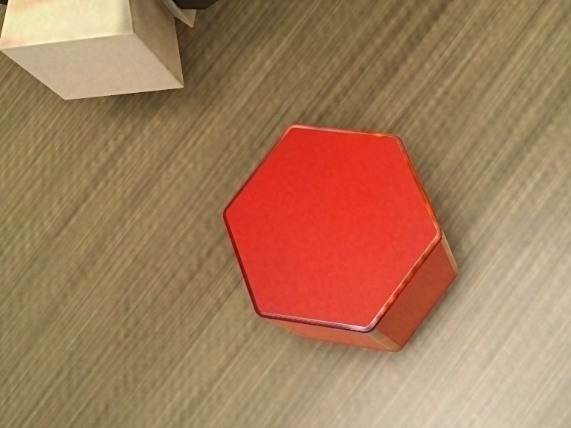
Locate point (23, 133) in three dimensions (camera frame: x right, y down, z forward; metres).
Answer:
(-0.072, -0.022, 0.244)

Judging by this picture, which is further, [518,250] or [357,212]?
[518,250]

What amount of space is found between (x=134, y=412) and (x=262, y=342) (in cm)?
3.6

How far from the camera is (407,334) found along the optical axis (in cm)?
19.4

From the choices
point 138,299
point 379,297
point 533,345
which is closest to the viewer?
point 379,297

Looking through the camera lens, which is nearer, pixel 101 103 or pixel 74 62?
pixel 74 62

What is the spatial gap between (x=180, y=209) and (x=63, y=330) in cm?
4.3

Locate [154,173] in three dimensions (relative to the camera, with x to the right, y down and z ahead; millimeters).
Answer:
(-34, -11, 230)

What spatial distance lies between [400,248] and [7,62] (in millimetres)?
141

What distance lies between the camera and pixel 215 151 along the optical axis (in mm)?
227

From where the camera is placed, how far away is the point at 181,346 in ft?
0.711

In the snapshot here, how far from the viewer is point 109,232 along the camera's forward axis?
0.754 ft

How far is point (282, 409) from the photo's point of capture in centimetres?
20.6

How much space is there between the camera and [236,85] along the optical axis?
231mm

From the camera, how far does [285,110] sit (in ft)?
0.739

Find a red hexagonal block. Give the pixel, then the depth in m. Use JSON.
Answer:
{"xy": [367, 258], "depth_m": 0.167}

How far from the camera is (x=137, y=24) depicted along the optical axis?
187mm

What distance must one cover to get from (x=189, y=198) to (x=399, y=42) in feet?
0.219
